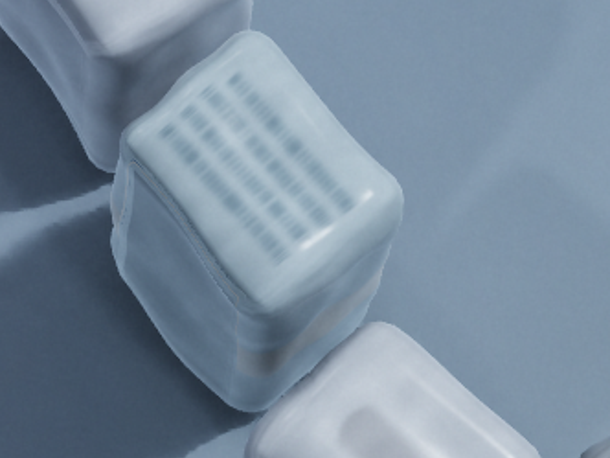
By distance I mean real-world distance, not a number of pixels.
Can you estimate how far the point at (24, 254) is from the point at (158, 11)? Tell me briefly.
Answer: About 0.5 feet.
how far away is the point at (78, 405) from the camera in this shot
Tell me briefly.
Answer: Close to 4.4 feet.
Can you tell how far the point at (10, 337) is from the camera? Answer in a sentence.
Answer: I'd say 4.5 feet.
Tell me how far into the scene the point at (158, 11) sits, measured from the camera. Tell me briefly.
Answer: 4.0 feet.
Report the depth value at the point at (24, 254). Answer in a sentence.
Answer: The camera is 4.5 feet from the point at (24, 254).
